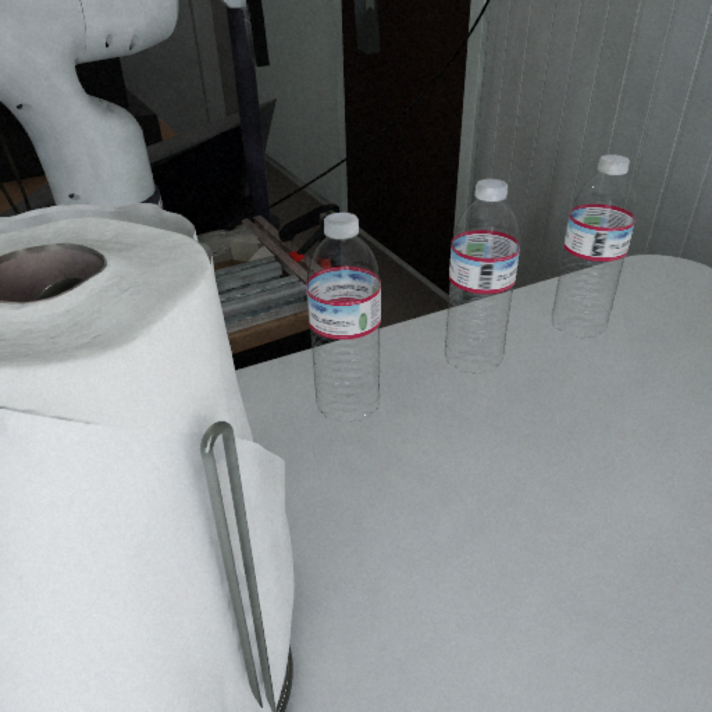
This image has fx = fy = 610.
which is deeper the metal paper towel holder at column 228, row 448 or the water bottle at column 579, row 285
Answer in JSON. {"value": "water bottle"}
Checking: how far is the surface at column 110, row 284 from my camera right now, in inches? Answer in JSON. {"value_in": 8.3}
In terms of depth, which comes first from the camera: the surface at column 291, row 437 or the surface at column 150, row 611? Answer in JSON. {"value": "surface at column 150, row 611"}
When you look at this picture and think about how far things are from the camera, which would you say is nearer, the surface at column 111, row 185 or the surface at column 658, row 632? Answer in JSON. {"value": "surface at column 658, row 632"}
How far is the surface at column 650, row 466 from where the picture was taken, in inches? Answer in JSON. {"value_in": 20.7}
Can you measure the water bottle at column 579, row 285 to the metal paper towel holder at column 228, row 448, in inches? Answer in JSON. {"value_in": 20.6}
